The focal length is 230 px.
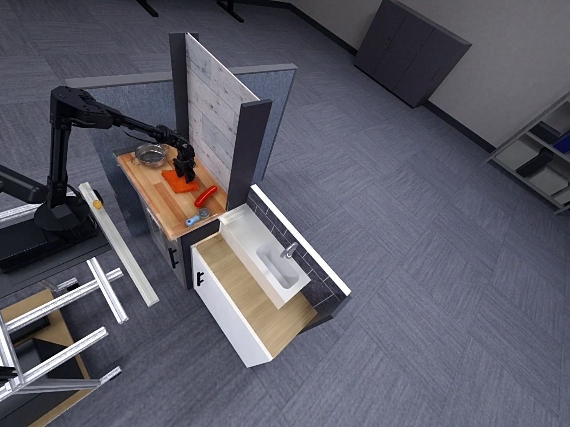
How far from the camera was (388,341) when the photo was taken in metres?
1.356

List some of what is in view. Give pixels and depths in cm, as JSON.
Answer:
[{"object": "silver metal pot", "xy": [150, 153], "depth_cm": 87.8}, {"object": "white cabinet panel", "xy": [255, 355], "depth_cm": 82.7}, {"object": "orange folded cloth", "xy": [170, 177], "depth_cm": 83.4}]

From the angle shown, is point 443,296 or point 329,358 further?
point 443,296

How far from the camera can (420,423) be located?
3.810 feet

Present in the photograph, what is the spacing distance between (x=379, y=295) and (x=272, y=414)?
910mm

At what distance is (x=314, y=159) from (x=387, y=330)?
1.460 m

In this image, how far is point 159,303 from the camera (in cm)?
113.0

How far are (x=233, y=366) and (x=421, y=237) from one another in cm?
173.7

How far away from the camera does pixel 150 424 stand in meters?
0.893

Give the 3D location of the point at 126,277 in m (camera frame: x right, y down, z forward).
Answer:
(-0.792, 0.321, 1.152)

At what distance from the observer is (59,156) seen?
1.575 feet

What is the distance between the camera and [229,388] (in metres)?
1.022

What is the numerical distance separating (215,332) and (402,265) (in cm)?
136.5

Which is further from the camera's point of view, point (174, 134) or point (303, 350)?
point (303, 350)

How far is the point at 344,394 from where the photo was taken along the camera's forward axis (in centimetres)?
113.7

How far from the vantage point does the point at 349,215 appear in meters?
1.858

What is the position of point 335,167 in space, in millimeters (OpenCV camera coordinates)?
(469, -427, 2162)

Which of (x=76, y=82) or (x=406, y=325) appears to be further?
(x=406, y=325)
